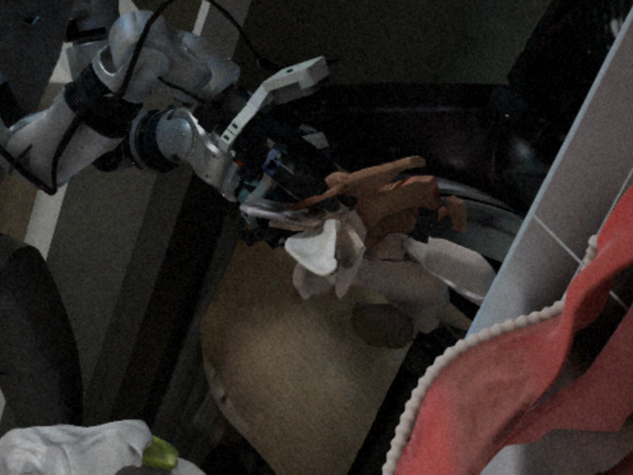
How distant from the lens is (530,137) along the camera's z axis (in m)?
1.832

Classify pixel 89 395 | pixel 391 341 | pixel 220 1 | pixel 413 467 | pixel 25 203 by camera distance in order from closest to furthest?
pixel 413 467 < pixel 391 341 < pixel 220 1 < pixel 25 203 < pixel 89 395

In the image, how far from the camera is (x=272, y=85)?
109.0cm

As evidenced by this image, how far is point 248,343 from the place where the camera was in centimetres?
161.4

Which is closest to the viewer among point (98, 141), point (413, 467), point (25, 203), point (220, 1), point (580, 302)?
point (580, 302)

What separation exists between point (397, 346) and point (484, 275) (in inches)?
9.42

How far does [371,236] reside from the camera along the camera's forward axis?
1201mm

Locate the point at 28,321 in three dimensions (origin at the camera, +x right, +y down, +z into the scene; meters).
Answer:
(-0.357, 0.104, 1.557)

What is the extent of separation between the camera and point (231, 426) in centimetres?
168.7

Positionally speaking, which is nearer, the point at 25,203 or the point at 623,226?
the point at 623,226

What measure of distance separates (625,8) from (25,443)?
103.9cm

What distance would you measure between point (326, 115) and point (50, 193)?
666mm

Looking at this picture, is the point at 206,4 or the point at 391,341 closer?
the point at 391,341

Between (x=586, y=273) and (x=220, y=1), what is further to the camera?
(x=220, y=1)

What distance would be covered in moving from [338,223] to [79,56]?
437mm

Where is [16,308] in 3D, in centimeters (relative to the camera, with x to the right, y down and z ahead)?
(-36.9, 8.7, 154.6)

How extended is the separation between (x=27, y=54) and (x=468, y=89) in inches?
30.60

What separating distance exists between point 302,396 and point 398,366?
17.5 cm

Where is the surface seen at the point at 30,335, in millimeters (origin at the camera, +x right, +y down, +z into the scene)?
(-355, 122, 1562)

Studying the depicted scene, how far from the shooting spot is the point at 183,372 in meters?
1.836

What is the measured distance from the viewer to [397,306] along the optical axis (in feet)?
4.215

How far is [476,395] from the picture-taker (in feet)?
2.844

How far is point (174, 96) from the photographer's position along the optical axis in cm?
112.8
